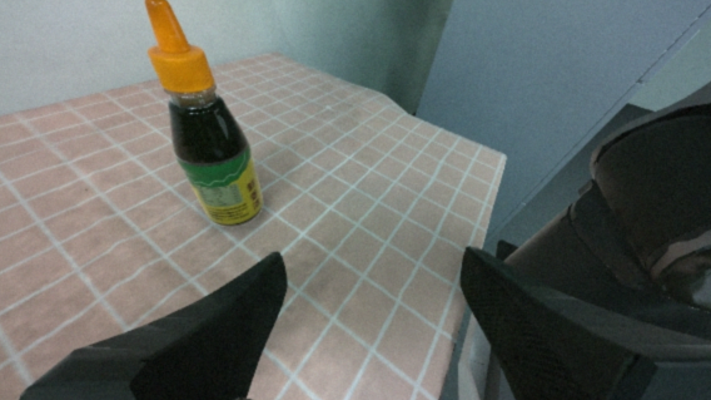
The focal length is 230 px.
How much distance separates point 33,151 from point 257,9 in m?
0.467

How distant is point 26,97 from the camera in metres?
0.328

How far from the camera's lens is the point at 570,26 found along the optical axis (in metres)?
0.502

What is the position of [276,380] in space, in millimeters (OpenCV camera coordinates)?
(-56, 127, 168)

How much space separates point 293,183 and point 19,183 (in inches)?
10.84

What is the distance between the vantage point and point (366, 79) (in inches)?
42.72

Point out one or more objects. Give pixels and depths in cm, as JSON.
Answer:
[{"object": "seasoning bottle", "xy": [213, 174], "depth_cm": 18.9}]

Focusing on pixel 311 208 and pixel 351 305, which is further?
pixel 311 208

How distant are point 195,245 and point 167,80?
148 mm

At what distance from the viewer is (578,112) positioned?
574mm

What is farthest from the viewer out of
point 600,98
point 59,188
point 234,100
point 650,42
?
point 600,98

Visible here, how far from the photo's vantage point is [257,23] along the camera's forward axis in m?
0.539

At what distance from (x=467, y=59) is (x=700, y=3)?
38.9 centimetres

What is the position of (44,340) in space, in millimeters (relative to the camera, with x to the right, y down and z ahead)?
(-216, 97, 169)

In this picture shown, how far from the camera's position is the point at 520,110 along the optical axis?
64.0 cm

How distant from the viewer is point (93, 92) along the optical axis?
1.238 ft

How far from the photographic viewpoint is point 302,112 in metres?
0.422

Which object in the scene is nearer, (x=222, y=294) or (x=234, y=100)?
(x=222, y=294)
